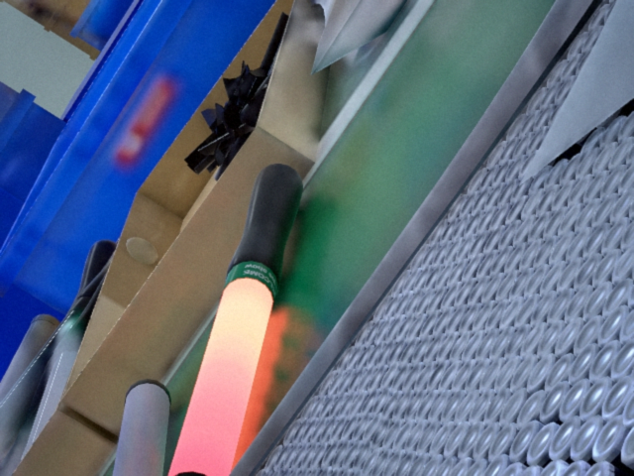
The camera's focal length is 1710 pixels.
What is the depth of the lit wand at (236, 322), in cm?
88.8
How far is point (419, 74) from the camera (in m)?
0.941
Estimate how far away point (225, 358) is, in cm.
85.3
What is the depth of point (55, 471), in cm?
115.6
